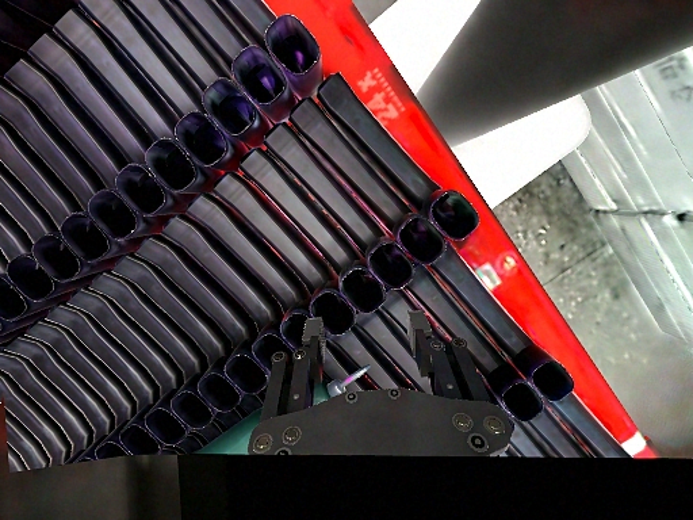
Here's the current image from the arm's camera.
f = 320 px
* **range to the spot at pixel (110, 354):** 264 mm
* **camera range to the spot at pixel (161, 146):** 204 mm
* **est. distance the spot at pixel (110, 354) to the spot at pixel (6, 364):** 89 mm
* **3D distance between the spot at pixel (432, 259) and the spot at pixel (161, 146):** 190 mm
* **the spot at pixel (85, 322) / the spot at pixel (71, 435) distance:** 107 mm
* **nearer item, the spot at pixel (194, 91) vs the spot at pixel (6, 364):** the spot at pixel (194, 91)
